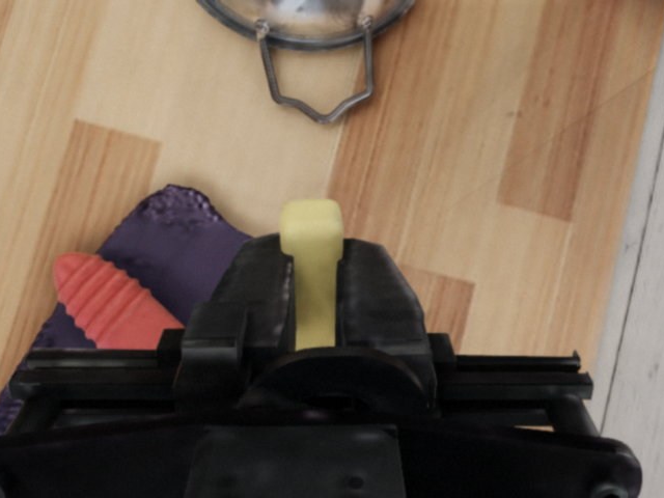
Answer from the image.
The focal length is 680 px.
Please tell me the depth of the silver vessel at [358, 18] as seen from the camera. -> About 0.236 m
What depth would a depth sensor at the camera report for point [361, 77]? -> About 0.247 m
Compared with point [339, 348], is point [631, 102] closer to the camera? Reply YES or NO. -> NO
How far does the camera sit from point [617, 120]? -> About 0.257 m
